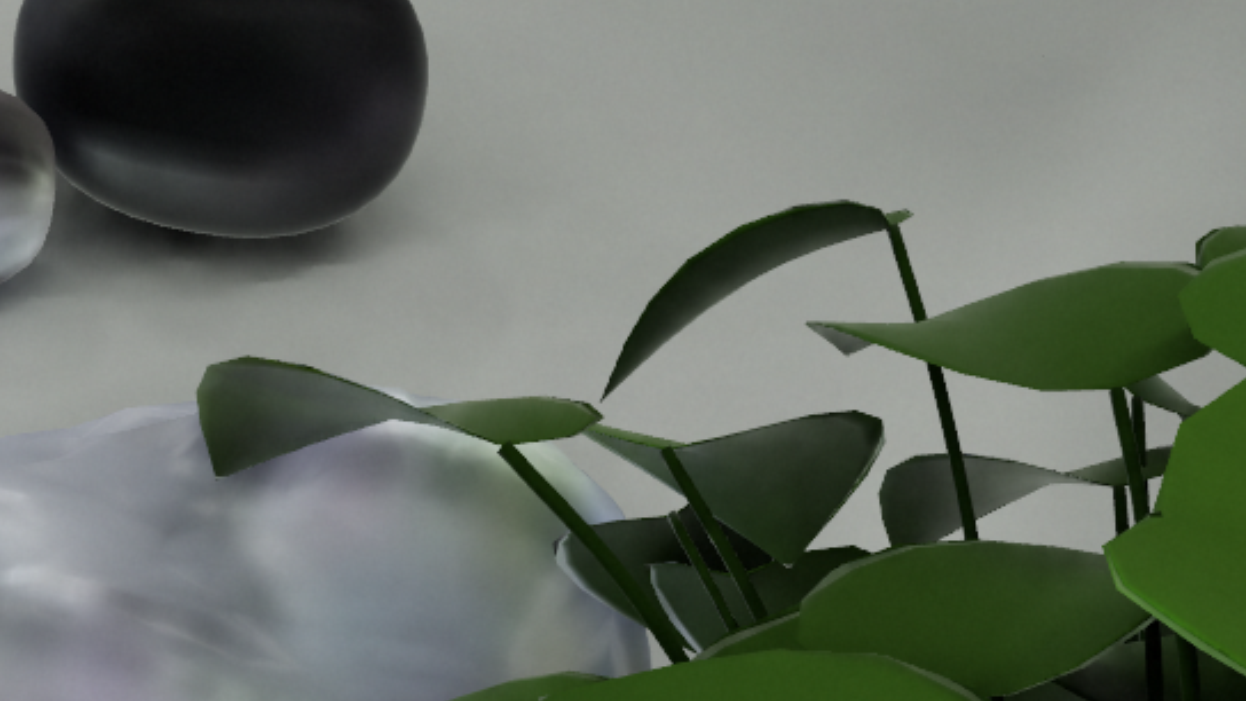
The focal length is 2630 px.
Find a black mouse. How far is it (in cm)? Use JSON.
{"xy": [150, 104], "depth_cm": 73.6}
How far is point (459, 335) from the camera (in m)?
0.77
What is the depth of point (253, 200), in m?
0.76
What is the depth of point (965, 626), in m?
0.34
